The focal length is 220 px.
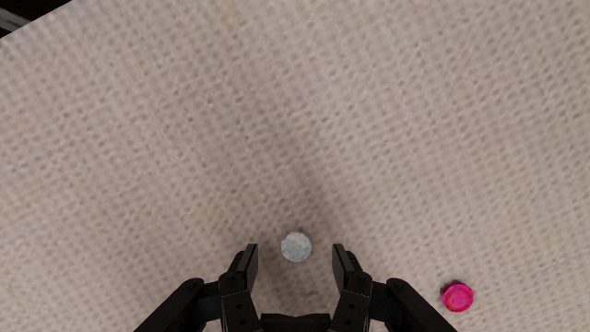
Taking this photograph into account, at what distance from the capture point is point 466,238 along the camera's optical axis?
0.20 m

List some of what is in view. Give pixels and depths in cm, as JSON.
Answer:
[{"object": "pink disc", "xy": [458, 299], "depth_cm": 20.5}, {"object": "pale round disc", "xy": [300, 248], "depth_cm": 19.8}]

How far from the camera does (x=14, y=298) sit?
21.0cm

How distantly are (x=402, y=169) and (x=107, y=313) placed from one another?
1.020 ft

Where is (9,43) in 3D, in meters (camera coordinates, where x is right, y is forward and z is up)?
(-0.235, 0.181, 0.101)

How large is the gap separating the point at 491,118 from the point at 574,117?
0.239 ft

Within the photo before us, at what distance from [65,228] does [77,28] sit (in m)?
0.17

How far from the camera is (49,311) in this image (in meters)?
0.21

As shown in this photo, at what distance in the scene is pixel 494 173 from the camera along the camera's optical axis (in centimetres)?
19.7

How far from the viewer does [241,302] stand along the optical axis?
97mm

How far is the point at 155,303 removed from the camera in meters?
0.21

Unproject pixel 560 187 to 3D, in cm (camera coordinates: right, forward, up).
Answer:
(24.1, 19.9, -2.0)

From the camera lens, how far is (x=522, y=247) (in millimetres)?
206

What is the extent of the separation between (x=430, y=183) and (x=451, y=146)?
37 millimetres

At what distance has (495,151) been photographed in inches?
7.67
